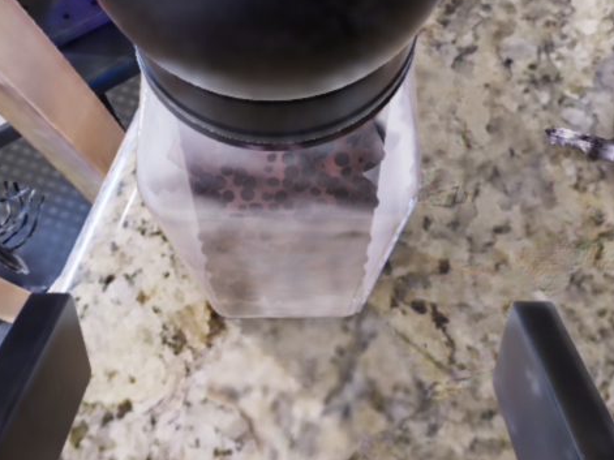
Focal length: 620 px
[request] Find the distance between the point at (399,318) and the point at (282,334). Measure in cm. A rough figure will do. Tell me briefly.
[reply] About 4 cm apart.
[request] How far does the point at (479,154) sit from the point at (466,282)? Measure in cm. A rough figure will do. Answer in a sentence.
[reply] My estimate is 5 cm.
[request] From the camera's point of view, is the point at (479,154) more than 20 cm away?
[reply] Yes
